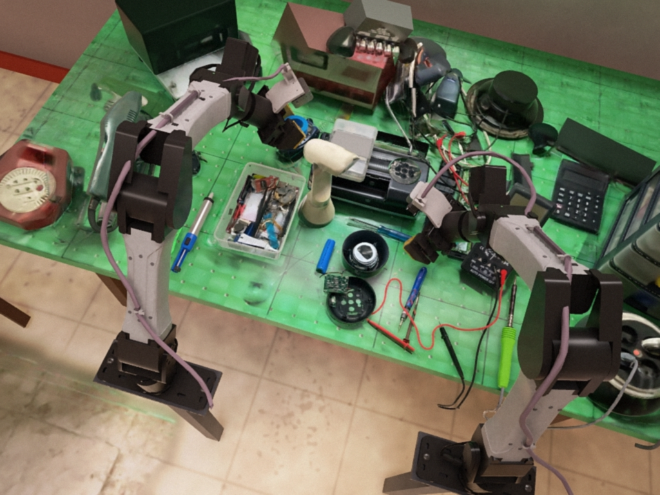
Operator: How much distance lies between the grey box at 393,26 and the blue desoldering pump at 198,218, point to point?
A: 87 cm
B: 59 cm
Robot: B: 59 cm
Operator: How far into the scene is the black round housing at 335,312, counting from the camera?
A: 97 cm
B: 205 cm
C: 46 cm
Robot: A: 97 cm
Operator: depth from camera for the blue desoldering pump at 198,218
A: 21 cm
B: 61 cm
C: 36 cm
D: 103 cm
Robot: D: 103 cm
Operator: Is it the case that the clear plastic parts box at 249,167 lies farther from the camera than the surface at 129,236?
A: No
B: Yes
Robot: B: Yes
